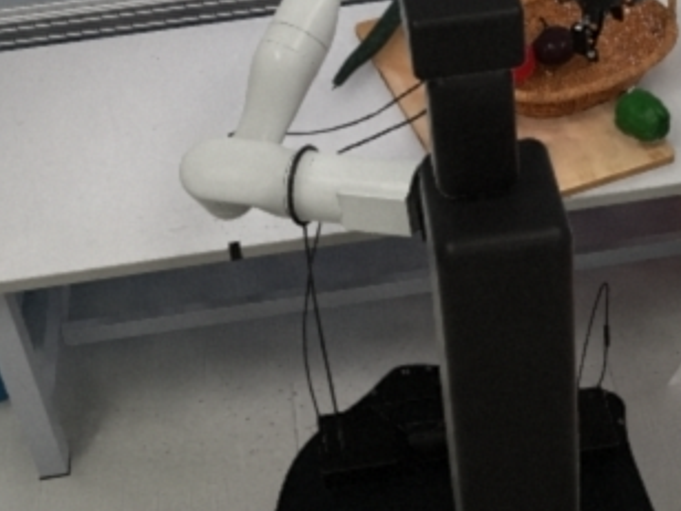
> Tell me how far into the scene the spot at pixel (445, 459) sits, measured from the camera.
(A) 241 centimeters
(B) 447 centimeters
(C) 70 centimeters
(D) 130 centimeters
A
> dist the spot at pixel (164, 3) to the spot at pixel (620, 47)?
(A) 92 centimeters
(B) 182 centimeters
A
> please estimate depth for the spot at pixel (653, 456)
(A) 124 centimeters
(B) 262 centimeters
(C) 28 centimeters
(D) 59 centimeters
B
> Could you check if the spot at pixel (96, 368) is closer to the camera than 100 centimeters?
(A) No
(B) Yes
A
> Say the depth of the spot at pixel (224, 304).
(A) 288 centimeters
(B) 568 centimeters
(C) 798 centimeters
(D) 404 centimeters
A
